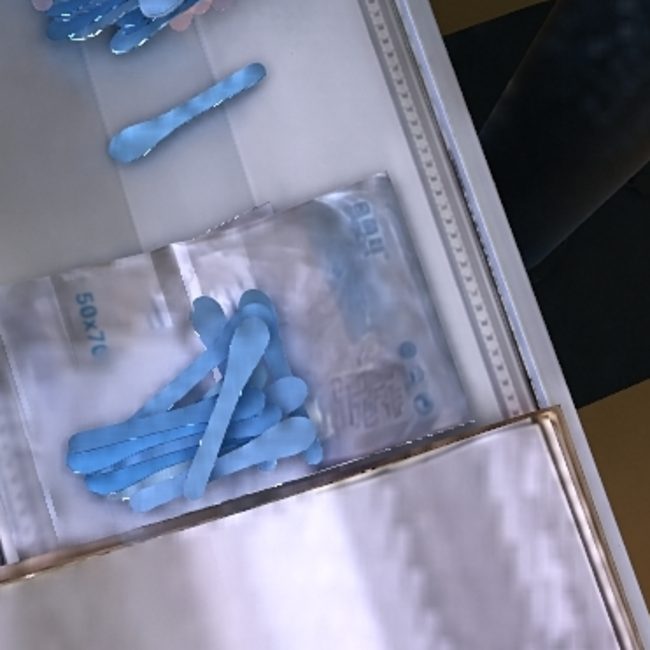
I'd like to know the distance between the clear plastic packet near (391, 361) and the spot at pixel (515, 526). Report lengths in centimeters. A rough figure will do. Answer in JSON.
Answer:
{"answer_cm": 13}
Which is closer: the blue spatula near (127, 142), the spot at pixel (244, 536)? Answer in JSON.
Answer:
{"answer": "spot at pixel (244, 536)"}
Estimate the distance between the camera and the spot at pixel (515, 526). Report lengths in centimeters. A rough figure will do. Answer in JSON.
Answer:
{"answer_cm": 48}
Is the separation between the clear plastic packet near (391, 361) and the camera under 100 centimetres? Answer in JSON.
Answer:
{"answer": true}
